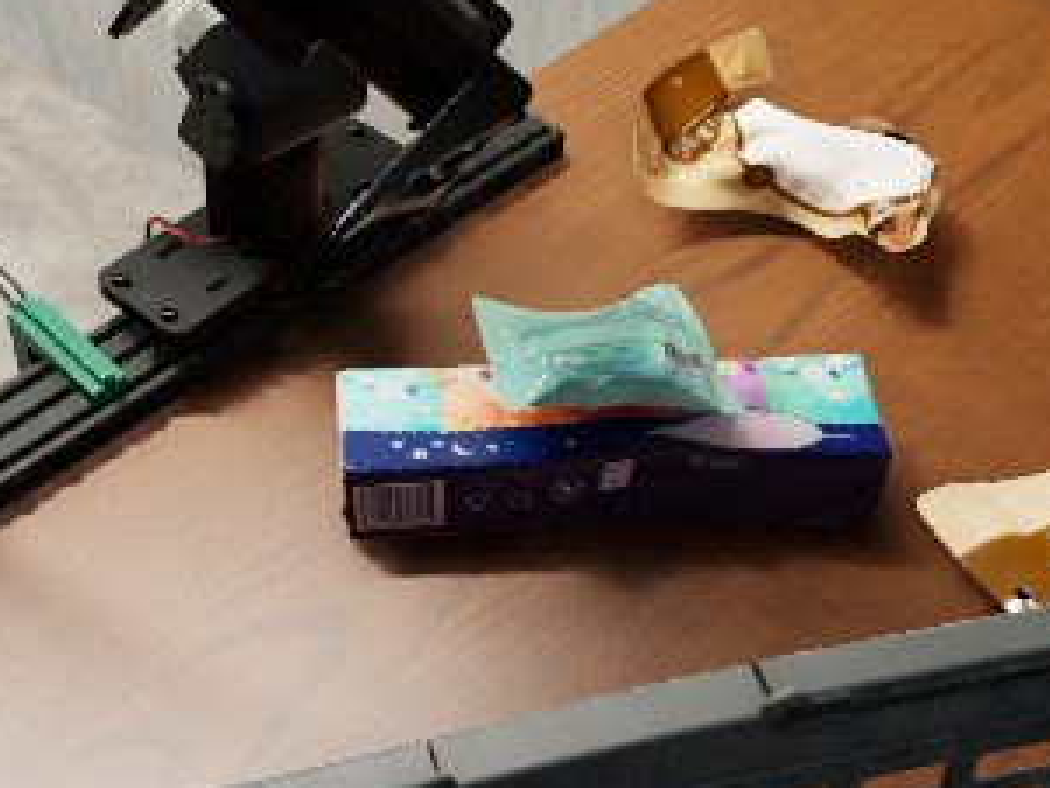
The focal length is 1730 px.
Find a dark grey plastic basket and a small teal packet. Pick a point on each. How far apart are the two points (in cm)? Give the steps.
Dark grey plastic basket: pixel (911, 698), depth ~ 47.8 cm
Small teal packet: pixel (659, 323), depth ~ 82.5 cm
Difference in the image plane ~ 12.5 cm
Depth difference = 82.5 - 47.8 = 34.7 cm
Total distance = sqrt(difference in the image plane**2 + depth difference**2) = sqrt(12.5**2 + 34.7**2) = 36.9 cm
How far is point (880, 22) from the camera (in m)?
1.168
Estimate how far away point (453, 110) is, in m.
0.598
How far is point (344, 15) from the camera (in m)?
0.632
